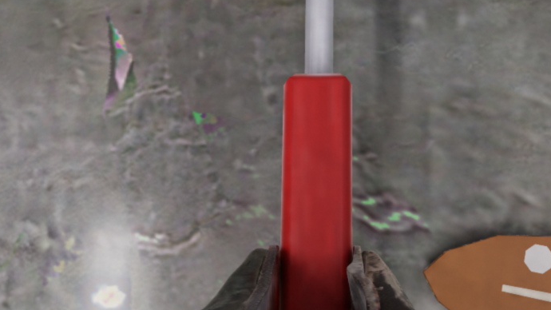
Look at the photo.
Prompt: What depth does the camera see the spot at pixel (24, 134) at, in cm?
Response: 20.6 cm

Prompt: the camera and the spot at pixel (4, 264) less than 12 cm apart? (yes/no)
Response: no

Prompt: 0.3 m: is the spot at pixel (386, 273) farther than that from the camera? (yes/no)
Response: no

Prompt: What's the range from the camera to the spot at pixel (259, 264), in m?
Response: 0.132 m

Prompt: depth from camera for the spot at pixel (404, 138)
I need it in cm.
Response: 19.4 cm

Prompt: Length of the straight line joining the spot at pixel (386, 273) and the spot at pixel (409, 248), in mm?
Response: 66 mm

